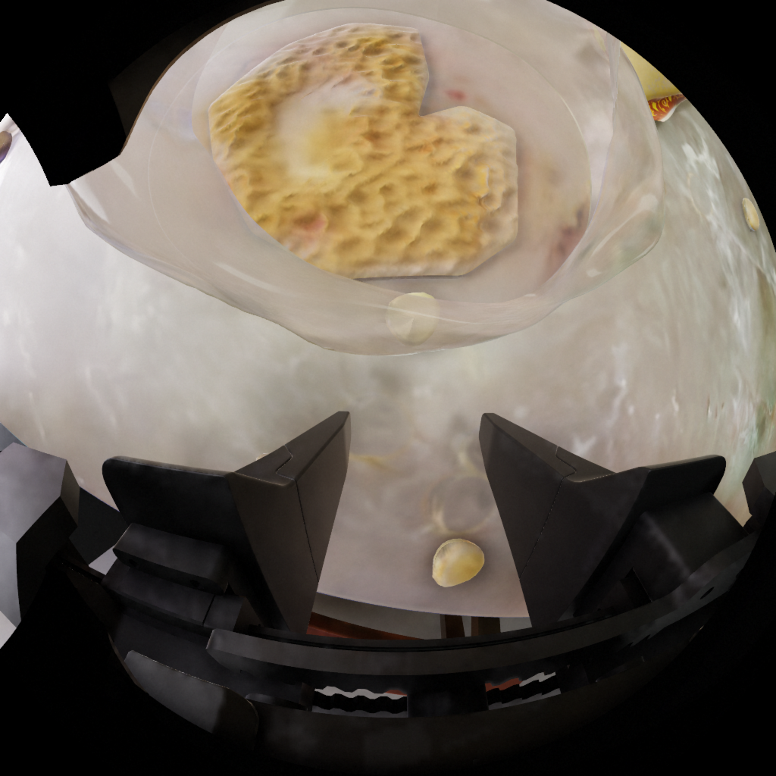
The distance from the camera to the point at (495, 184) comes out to 0.120 m.
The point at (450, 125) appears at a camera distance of 0.115 m.
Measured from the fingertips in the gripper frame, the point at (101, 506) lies 0.300 m left, 0.139 m down and 0.053 m forward.
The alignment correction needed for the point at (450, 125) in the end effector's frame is 0.019 m right and 0.126 m up.
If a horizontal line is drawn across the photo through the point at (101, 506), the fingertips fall above it.
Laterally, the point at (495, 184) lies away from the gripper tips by 0.037 m right.
